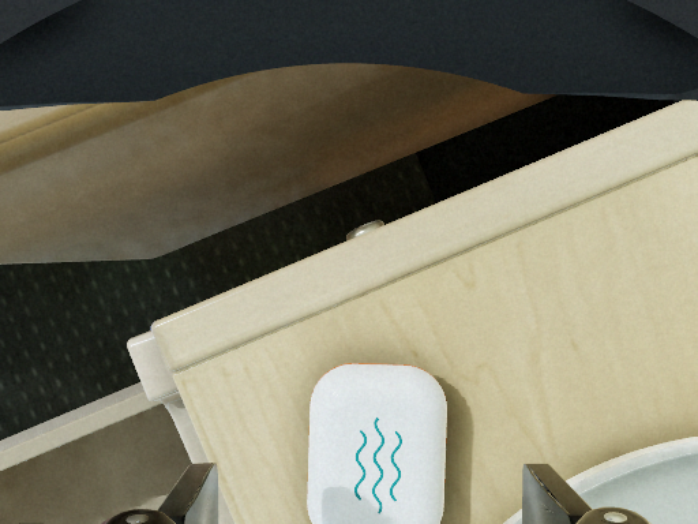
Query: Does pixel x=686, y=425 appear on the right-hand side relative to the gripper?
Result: yes
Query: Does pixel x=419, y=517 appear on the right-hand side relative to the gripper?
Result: yes
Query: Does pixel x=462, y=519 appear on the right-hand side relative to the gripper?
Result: yes
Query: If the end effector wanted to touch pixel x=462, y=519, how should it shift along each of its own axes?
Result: right: 0.034m, down: 0.030m and forward: 0.054m
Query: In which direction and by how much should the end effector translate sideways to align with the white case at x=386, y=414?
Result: right: 0.006m
